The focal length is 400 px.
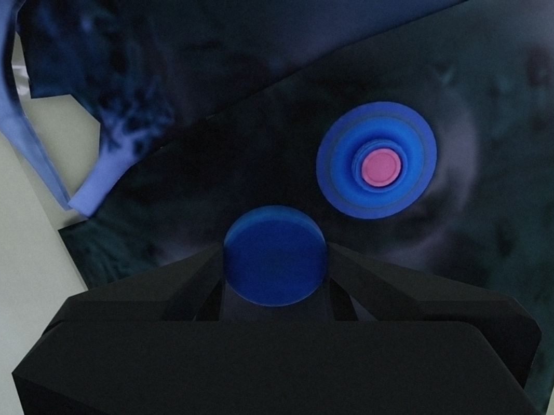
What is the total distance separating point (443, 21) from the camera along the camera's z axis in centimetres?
15.2

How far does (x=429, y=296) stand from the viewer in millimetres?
70

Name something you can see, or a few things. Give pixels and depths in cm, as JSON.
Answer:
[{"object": "blue valve cap", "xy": [275, 238], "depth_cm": 13.1}]

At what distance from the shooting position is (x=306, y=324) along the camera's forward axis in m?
0.062

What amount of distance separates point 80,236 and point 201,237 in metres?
0.059

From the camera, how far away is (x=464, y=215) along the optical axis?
0.599 feet

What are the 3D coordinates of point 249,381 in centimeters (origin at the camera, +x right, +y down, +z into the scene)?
(-0.4, 2.4, 5.5)

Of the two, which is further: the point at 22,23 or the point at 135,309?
the point at 22,23

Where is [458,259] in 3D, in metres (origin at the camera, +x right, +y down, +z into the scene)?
(0.084, 0.024, 0.188)

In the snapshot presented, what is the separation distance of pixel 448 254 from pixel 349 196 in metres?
0.055

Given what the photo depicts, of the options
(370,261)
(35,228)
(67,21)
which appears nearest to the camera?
(370,261)

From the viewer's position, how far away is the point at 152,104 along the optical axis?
16.0 cm

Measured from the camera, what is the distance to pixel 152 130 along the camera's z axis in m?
0.165

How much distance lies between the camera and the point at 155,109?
0.161 metres

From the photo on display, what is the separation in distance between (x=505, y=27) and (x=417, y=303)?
0.444 feet

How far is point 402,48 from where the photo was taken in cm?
15.6

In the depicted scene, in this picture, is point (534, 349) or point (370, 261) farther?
point (370, 261)

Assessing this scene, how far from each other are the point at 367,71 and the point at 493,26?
4.8 centimetres
